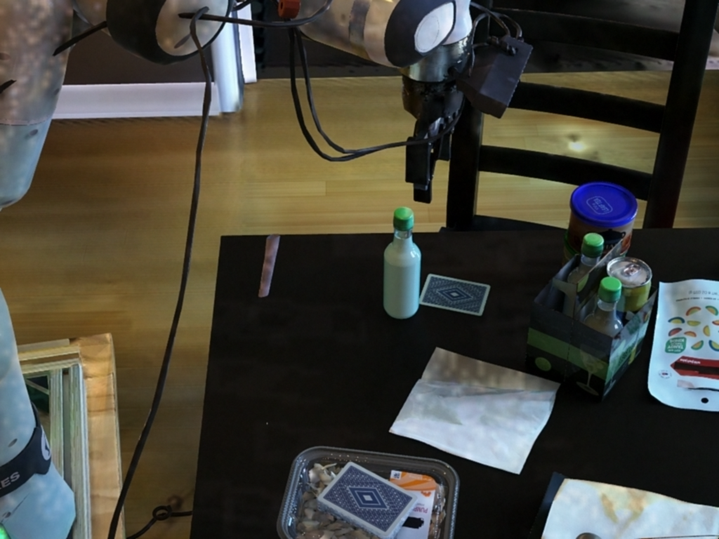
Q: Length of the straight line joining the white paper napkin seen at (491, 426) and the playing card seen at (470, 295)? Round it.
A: 0.2 m
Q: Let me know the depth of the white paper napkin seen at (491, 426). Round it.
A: 1.5 m
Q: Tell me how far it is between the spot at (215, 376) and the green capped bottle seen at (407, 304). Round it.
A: 0.3 m
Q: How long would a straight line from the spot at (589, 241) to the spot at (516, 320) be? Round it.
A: 0.2 m
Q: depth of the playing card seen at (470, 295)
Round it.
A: 1.6 m
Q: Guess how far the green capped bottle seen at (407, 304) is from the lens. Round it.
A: 1.6 m
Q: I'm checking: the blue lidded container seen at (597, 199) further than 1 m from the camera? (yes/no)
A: yes
